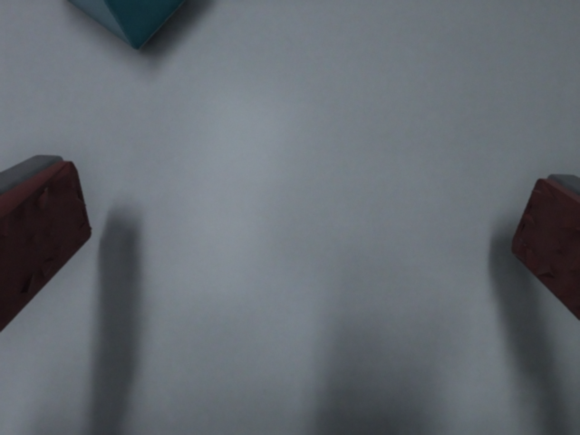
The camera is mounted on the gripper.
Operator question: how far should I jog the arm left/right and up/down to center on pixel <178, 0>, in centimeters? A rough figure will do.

left 3 centimeters / up 4 centimeters

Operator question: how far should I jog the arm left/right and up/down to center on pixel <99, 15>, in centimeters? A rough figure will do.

left 5 centimeters / up 3 centimeters

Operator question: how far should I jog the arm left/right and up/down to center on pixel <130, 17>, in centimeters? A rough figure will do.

left 4 centimeters / up 3 centimeters

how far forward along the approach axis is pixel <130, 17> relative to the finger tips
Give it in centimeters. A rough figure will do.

4 centimeters

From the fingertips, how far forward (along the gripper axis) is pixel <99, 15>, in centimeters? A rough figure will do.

4 centimeters

